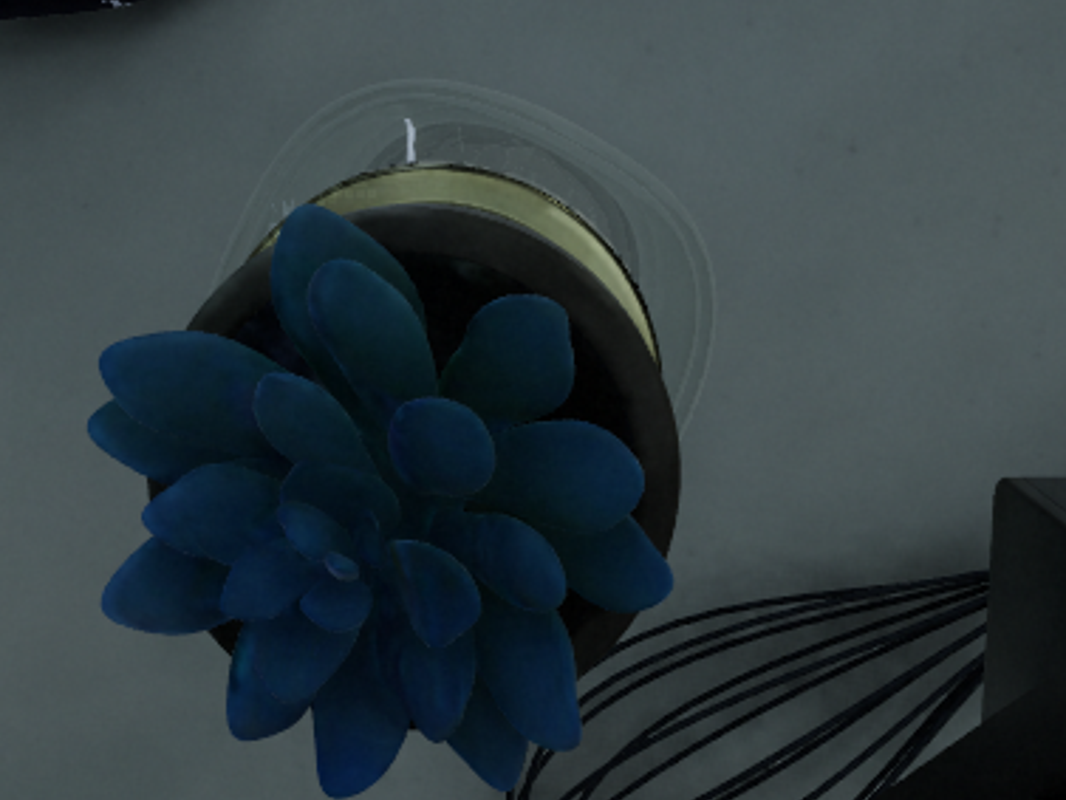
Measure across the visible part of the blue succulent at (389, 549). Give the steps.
Real span ≈ 5.9 cm
Endpoints: (372, 206), (400, 748)
Span in pixels = √((400 - 372)² + (748 - 206)²) = 543 px
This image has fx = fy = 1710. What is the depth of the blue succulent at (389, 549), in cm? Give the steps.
Depth = focal length · real span / span in pixels = 1710 · 5.9 / 543 = 18.6 cm
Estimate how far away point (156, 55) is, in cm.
40.7
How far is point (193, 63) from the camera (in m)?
0.41
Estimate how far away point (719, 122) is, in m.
0.41
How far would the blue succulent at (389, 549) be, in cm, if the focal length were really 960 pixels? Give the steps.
Depth = focal length · real span / span in pixels = 960 · 5.9 / 543 = 10.4 cm
